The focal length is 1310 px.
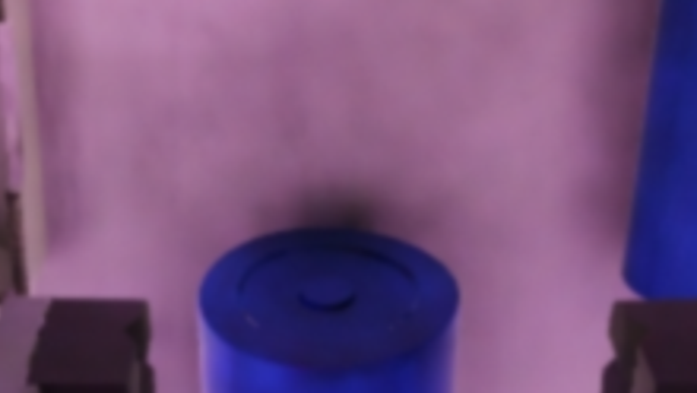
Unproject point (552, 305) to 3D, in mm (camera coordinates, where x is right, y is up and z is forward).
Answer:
(28, -15, 182)

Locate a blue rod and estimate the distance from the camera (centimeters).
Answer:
(695, 30), 14.9 centimeters

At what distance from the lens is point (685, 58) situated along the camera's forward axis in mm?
151

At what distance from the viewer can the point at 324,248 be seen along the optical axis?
0.560 feet

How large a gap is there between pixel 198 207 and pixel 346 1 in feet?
0.114

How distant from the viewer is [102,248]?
175 millimetres

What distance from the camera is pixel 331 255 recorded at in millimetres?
170

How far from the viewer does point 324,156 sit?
170 mm

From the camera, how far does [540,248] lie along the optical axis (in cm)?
17.7

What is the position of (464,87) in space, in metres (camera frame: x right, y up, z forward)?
(0.015, 0.014, 0.166)

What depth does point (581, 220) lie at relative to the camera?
17.5 centimetres

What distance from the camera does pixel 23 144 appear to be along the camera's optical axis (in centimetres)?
15.8

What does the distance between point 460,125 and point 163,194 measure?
0.131 ft
